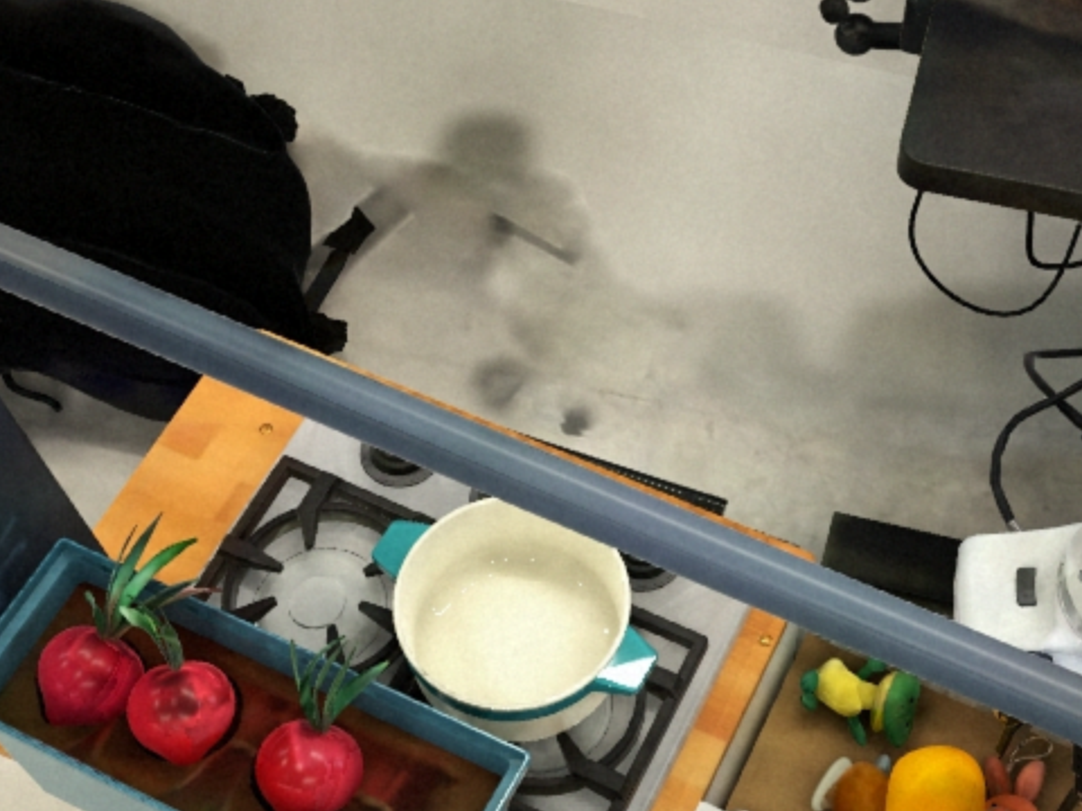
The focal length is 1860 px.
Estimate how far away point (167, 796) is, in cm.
86.3
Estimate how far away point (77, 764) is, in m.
0.845
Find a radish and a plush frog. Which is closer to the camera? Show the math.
Radish: at (84, 692), depth ≈ 86.8 cm
Plush frog: at (857, 697), depth ≈ 110.6 cm
Depths: 86.8 < 110.6
Answer: radish
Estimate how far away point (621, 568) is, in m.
0.975
